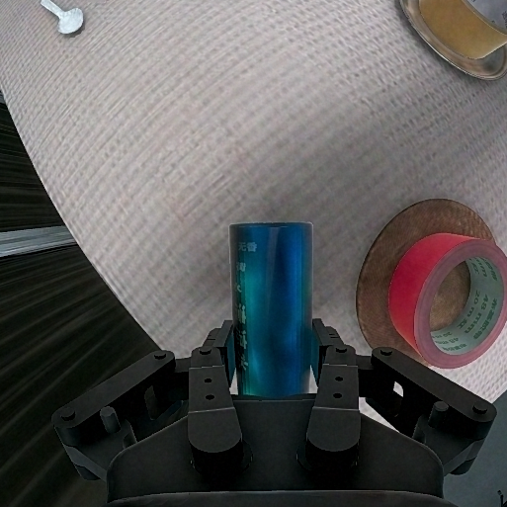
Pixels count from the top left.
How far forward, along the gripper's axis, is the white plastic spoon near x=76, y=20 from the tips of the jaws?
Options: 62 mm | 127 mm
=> 62 mm
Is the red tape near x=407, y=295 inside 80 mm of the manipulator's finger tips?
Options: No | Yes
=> No
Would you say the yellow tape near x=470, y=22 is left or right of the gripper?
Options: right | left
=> right
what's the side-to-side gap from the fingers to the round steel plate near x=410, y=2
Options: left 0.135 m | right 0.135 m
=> right 0.135 m
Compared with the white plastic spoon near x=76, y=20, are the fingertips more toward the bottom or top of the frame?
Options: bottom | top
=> bottom
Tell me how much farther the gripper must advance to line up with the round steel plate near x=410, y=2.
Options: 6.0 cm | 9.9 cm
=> 6.0 cm
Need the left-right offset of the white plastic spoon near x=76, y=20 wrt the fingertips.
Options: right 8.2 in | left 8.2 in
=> left 8.2 in
